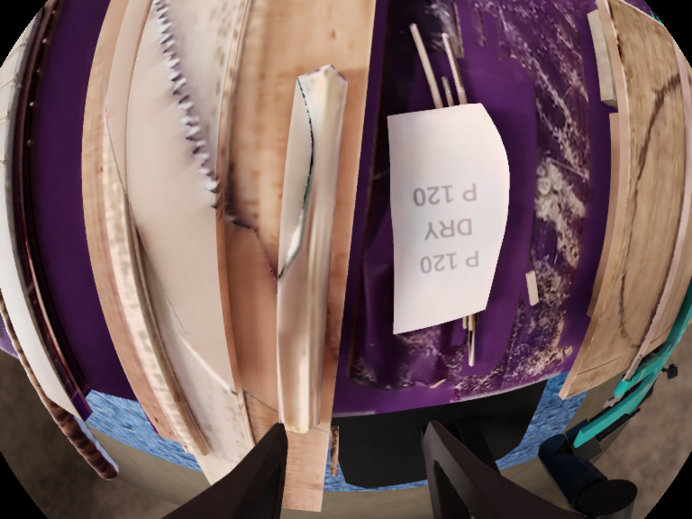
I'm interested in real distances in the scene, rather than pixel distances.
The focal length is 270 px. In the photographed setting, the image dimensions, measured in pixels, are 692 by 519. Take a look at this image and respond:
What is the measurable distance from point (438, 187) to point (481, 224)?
0.029m

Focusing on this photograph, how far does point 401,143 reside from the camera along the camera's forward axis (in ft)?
0.378

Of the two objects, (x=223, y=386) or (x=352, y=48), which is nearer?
(x=352, y=48)

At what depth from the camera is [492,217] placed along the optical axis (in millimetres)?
120

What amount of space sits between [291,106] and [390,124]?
45 mm

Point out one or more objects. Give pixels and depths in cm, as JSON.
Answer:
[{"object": "long pale plank", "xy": [175, 86], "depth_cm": 8.5}, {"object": "teal hacksaw", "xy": [610, 414], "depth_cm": 13.2}, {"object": "pale wood strip", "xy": [314, 170], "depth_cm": 9.7}, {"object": "thin sticks", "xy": [436, 91], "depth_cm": 10.5}]

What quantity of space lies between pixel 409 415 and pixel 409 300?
1.847 ft

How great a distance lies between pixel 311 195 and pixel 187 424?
6.65 inches

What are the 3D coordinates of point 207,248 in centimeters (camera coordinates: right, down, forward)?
(-6.0, -0.5, 10.7)

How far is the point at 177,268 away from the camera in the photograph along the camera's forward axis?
0.359 feet

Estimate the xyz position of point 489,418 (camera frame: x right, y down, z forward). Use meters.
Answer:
(0.392, 0.434, 0.583)

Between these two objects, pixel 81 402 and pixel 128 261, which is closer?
pixel 128 261

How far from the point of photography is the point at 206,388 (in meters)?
0.131

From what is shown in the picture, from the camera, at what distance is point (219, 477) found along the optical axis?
0.166m

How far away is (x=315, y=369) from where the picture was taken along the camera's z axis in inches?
4.85

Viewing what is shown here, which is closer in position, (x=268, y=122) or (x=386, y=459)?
(x=268, y=122)

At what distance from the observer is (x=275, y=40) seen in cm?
8.9

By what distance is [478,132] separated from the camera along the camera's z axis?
106 millimetres
